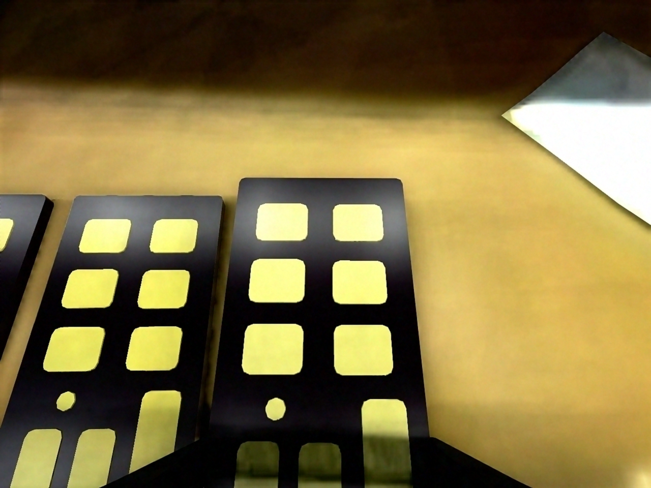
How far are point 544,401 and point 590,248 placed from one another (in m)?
0.062

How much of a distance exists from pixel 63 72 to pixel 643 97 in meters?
0.264

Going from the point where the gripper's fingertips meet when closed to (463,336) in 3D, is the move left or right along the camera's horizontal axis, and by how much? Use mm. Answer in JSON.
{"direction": "right", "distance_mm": 48}

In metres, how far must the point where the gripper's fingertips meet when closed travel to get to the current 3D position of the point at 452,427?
0.044

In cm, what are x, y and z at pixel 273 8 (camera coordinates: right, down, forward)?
(-2.7, -12.5, 18.3)

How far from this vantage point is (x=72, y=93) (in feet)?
0.505

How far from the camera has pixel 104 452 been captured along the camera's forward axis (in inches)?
3.71

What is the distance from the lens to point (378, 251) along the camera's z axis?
0.341 ft

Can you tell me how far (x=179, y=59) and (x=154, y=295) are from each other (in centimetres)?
11.9

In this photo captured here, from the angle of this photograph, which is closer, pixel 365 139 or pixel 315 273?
pixel 315 273

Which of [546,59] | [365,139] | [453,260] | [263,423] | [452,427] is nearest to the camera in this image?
[263,423]

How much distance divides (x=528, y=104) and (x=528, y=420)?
0.432 ft

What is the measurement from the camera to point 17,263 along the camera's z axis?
0.381ft

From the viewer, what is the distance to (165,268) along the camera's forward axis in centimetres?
11.7

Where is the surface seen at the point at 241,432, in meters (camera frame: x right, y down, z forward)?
(-0.020, 0.046, 0.084)

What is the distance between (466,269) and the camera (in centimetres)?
12.6

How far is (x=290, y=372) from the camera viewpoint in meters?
0.089

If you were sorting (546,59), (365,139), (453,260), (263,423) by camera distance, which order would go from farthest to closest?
(546,59), (365,139), (453,260), (263,423)

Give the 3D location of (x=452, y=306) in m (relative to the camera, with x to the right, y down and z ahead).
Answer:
(0.044, 0.022, 0.120)

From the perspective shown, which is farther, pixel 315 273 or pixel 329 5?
pixel 329 5

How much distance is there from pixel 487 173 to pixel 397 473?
0.116m

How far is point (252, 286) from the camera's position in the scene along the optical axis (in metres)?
0.099

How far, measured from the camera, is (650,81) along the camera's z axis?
16.1 centimetres

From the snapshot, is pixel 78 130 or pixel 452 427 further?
pixel 78 130

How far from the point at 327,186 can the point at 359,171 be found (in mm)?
34

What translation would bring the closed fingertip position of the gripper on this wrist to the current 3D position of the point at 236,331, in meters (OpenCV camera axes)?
(-0.023, -0.032, 0.006)
